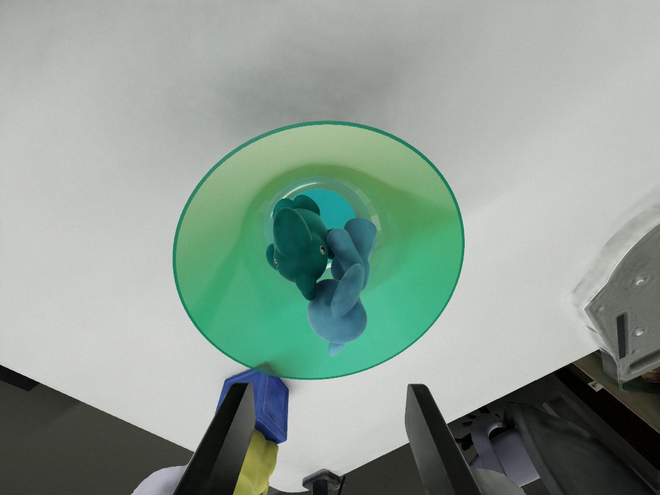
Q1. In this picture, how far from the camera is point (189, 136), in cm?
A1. 15.9 cm.

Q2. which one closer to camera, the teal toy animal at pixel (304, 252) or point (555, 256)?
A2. The teal toy animal at pixel (304, 252).

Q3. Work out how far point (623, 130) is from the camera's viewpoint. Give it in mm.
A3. 197 mm.

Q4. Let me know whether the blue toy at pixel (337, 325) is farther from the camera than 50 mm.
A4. Yes.

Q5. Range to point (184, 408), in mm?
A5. 273 mm.

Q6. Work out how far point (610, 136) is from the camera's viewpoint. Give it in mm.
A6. 198 mm.

